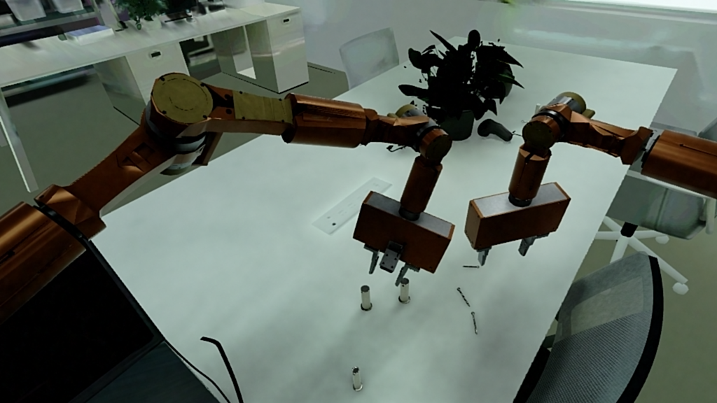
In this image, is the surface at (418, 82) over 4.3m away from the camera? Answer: no
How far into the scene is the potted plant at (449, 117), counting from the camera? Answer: 1.35m
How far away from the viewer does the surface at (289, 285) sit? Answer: 0.91m
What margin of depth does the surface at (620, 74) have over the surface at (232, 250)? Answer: 0.78m
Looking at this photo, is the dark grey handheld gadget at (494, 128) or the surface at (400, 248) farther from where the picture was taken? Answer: the dark grey handheld gadget at (494, 128)
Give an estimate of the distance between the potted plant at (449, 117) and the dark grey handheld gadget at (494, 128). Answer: 0.18m
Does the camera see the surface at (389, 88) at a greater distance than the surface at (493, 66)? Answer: yes
